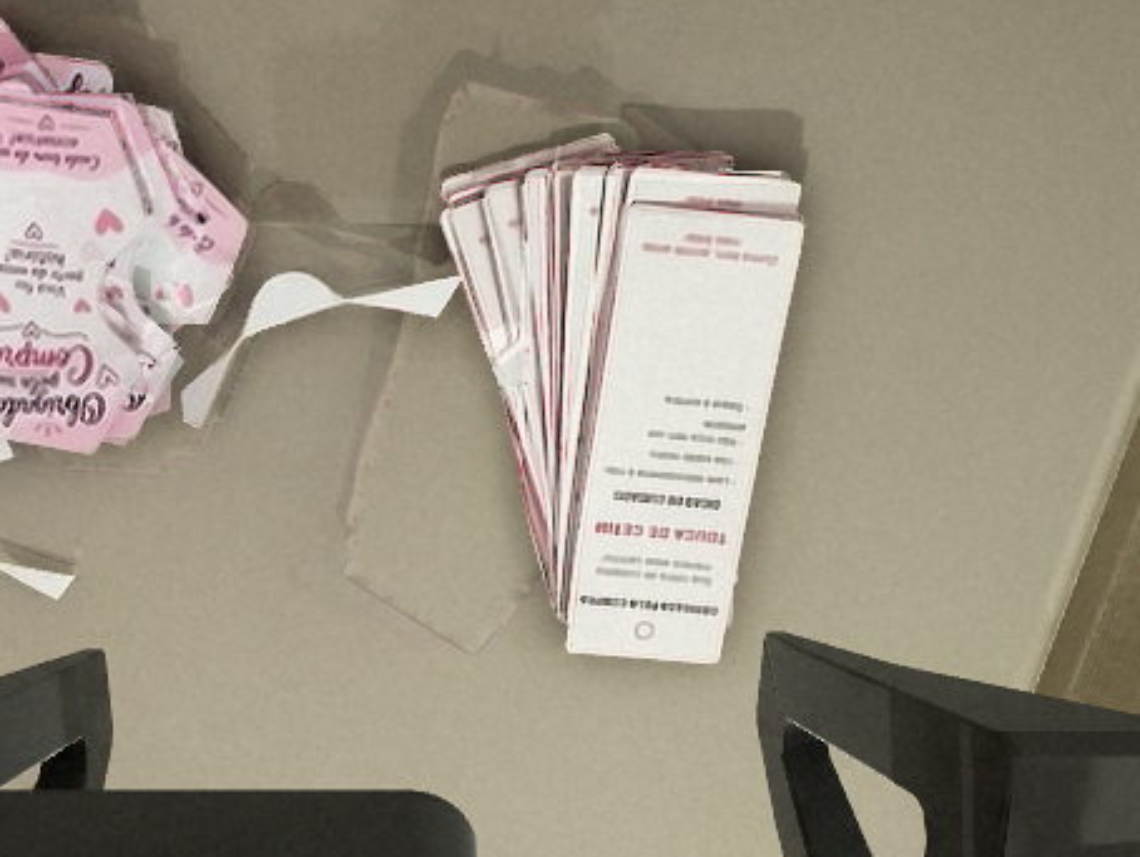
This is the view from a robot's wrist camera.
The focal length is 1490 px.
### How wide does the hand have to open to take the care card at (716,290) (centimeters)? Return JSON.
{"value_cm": 4.3}

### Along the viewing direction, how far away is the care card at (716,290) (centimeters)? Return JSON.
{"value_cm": 36.3}

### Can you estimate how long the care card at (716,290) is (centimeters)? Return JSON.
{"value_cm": 12.0}

